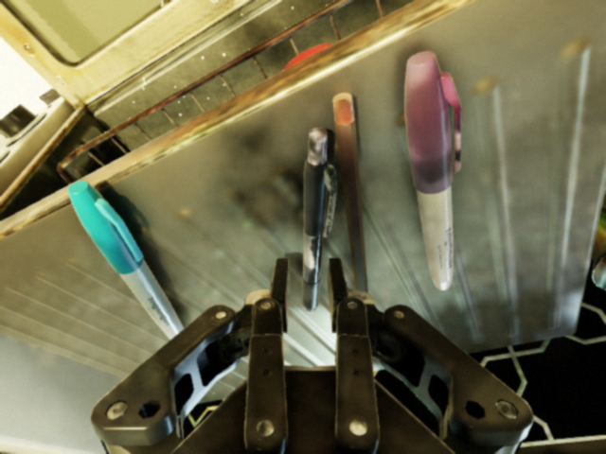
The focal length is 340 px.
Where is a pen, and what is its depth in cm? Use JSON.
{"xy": [317, 174], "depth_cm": 13.8}
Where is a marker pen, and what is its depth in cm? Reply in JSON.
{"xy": [439, 228], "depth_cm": 15.8}
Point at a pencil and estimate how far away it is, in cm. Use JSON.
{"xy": [352, 172], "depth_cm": 14.3}
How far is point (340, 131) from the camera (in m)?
0.13
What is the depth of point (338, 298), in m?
0.15
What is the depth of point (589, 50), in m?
0.11
